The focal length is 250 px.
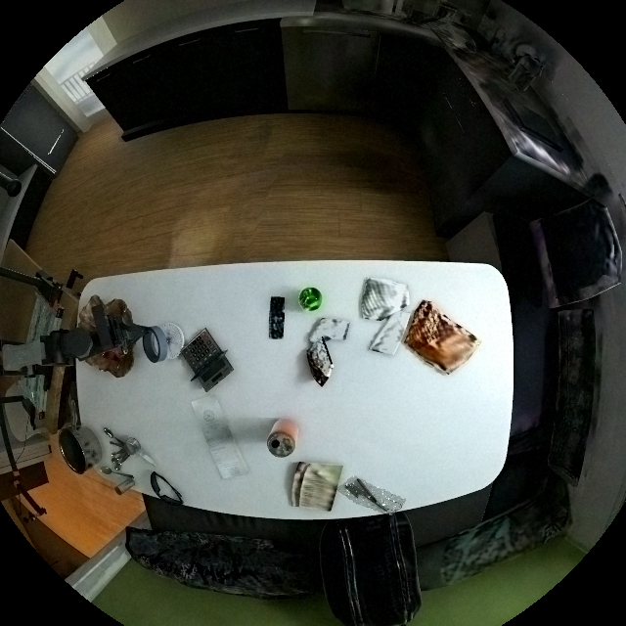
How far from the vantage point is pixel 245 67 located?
1.18 metres

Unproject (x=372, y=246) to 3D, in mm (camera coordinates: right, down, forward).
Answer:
(356, -397, 1450)

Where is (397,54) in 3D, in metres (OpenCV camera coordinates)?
(0.537, -1.641, 0.919)

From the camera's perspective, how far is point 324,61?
1.05m

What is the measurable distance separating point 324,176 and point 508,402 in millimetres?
1613

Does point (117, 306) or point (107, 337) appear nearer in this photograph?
point (107, 337)

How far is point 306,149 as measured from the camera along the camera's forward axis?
155.6cm

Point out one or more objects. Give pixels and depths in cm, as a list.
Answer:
- small packet [324, 363]: 59.9 cm
- drink can [283, 429]: 51.5 cm
- snack bag [435, 331]: 63.2 cm
- steel pot [76, 444]: 56.0 cm
- patterned bolster cushion [302, 573]: 59.5 cm

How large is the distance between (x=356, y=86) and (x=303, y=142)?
597mm

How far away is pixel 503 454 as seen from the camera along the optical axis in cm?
58.9

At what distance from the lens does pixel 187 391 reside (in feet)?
2.03

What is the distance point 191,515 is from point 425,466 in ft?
3.17

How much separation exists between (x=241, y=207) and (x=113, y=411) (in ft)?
4.43

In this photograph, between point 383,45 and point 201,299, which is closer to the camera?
point 201,299

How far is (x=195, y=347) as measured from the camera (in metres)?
0.62

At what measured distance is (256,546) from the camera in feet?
2.27

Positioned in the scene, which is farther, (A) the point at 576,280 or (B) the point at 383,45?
(B) the point at 383,45

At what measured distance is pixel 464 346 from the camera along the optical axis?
24.87 inches
